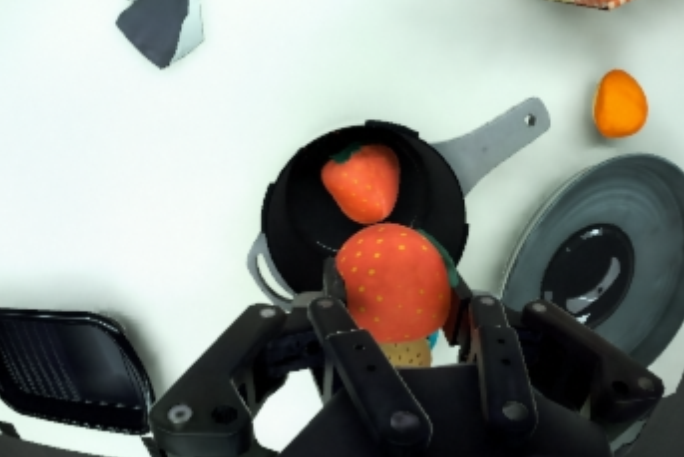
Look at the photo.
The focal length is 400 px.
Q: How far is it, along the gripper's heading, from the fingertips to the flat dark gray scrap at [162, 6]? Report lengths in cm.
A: roughly 13 cm
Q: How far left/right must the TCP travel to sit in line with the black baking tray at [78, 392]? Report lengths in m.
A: 0.30 m to the left
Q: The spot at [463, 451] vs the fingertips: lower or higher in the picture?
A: lower
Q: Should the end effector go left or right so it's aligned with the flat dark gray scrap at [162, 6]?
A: left
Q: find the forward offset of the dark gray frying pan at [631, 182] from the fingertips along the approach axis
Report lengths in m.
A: roughly 0.12 m
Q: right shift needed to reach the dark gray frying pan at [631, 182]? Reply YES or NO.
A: YES
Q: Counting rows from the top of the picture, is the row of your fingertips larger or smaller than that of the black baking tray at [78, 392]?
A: smaller
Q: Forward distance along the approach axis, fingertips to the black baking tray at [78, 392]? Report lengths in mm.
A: roughly 130 mm
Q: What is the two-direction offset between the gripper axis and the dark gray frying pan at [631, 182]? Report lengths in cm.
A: 24 cm to the right, 3 cm up
